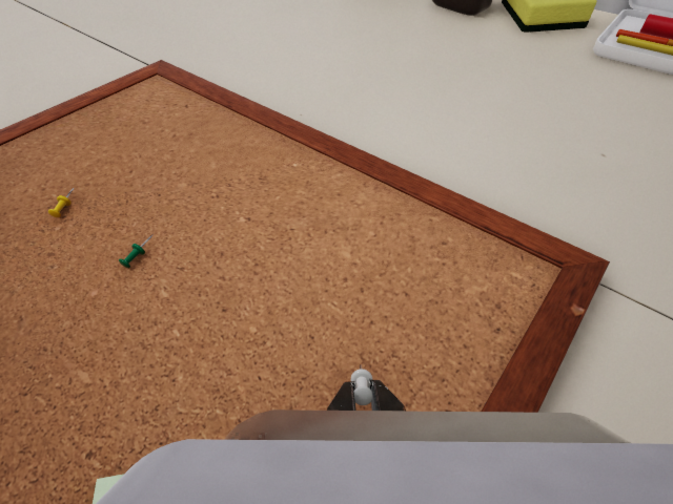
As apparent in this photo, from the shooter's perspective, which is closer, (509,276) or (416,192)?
(509,276)

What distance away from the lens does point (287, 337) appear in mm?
191

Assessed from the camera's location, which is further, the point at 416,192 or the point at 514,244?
the point at 416,192

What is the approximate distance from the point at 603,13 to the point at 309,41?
339 mm

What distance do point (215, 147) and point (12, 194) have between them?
0.132 metres

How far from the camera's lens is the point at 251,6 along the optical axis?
50.3 centimetres

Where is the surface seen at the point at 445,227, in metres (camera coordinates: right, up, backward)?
(0.063, 0.014, -0.235)

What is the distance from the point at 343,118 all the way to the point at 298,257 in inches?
6.47

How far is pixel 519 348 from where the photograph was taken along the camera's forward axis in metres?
0.183

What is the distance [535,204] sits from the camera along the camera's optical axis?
26.5 cm

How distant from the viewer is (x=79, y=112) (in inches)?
12.86

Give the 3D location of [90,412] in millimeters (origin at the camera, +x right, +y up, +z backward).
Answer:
(-103, -67, -170)

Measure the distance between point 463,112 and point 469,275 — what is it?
0.602 ft

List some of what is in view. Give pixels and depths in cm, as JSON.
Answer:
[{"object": "yellow writing utensil", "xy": [650, 47], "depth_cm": 38.1}]

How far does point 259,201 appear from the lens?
9.97 inches

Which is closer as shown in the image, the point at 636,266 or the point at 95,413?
the point at 95,413

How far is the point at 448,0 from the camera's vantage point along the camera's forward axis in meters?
0.471

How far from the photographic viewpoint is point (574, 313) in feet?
0.632
